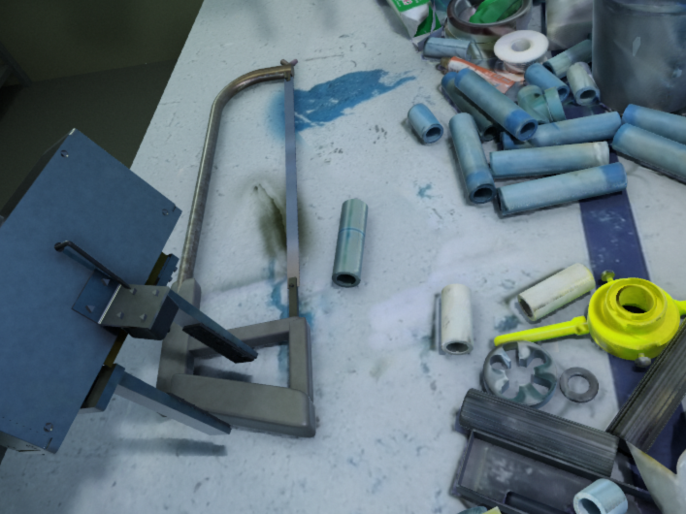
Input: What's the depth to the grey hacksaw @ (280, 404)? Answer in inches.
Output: 16.4 in
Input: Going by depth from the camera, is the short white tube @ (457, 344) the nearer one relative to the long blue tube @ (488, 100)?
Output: yes
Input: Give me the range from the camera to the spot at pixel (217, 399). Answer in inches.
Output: 17.0 in
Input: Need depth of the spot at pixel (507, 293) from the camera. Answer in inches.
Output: 17.9 in
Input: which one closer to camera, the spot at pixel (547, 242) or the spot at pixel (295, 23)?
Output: the spot at pixel (547, 242)
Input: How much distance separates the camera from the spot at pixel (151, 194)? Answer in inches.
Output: 14.8 in
